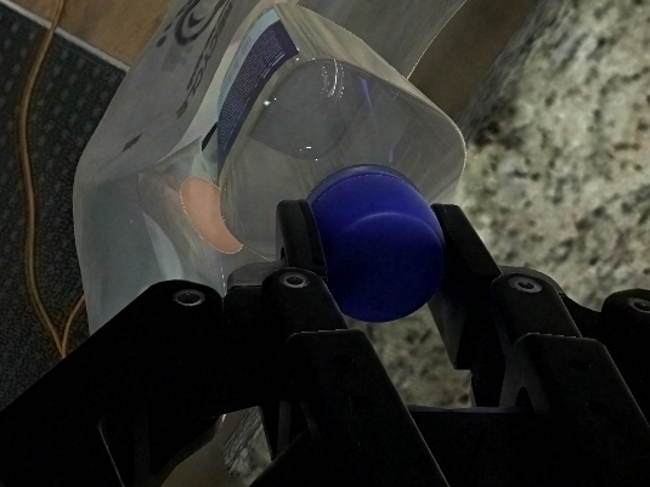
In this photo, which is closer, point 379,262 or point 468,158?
point 379,262

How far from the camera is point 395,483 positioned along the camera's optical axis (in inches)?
3.04

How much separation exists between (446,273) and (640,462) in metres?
0.072

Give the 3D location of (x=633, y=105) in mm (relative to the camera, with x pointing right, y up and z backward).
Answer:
(96, 43, -226)

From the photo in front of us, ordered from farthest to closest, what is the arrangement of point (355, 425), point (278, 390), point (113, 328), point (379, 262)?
point (379, 262) > point (278, 390) > point (113, 328) > point (355, 425)

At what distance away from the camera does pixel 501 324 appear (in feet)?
0.399

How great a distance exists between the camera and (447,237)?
0.504ft

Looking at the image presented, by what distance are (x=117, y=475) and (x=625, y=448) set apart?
0.060m

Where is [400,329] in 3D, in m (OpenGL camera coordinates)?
(0.026, -0.030, -0.251)

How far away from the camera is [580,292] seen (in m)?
0.253

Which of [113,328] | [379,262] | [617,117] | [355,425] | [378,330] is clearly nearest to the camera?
[355,425]

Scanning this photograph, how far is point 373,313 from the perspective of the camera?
15.6cm

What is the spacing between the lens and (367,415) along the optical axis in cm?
8.7

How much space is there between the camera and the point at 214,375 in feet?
0.390

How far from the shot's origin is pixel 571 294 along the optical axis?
0.253m

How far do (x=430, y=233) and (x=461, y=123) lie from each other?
0.341 ft

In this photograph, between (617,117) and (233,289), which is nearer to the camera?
(233,289)

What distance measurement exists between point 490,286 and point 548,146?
0.106 meters

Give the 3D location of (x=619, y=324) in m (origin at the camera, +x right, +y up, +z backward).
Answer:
(0.050, -0.014, -0.125)

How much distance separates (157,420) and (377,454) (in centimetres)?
5.5

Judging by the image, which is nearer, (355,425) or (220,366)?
(355,425)

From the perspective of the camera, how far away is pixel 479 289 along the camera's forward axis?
0.138 m

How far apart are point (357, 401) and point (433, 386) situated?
0.179m
